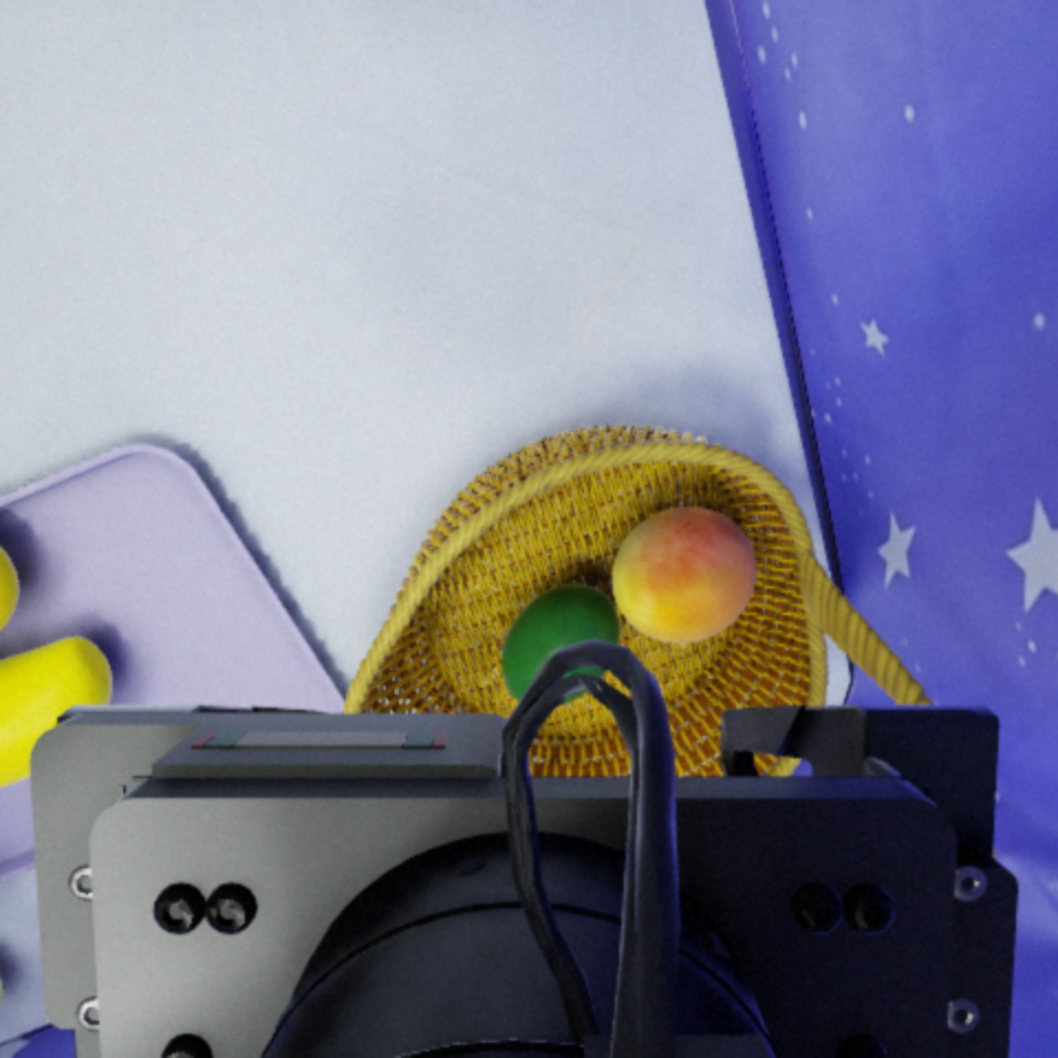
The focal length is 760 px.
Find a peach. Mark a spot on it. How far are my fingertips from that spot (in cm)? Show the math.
Where the fingertips would meet: at (533, 748), depth ≈ 19.1 cm
Peach: at (660, 596), depth ≈ 37.4 cm
Ahead = object depth - fingertip depth = 37.4 - 19.1 = 18.3 cm
Right of the fingertips ≈ 6.0 cm
Down from the fingertips ≈ -2.2 cm
Total distance = sqrt(ahead^2 + right^2 + down^2) = sqrt(18.3^2 + 6.0^2 + (-2.2)^2) = 19.4 cm
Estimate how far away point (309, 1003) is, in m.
0.07
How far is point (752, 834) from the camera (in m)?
0.09
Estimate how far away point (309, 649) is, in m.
0.43
